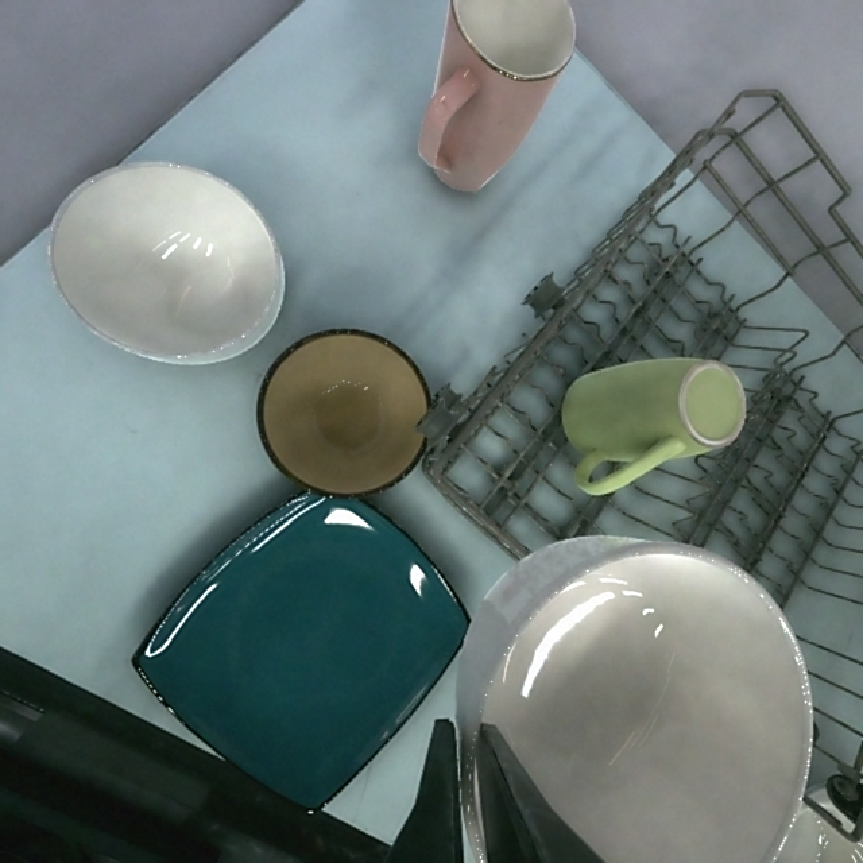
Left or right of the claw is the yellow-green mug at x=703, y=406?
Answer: right
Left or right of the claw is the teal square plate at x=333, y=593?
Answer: left
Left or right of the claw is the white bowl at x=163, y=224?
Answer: left
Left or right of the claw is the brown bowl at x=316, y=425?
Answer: left
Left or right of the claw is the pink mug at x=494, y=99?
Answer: right
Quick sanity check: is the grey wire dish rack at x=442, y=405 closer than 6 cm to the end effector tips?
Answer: no
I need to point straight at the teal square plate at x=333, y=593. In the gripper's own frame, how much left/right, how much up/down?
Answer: left: 8.5 cm and down: 10.0 cm
